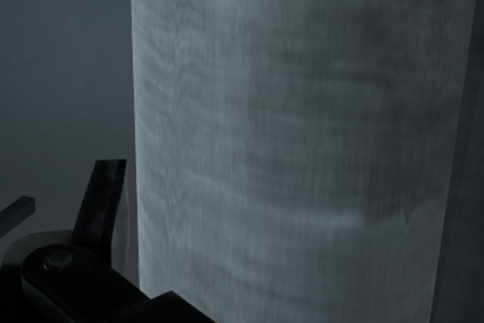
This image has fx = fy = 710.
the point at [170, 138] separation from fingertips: 4.2 cm
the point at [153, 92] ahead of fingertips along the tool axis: 3.7 cm
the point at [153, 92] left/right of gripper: Left
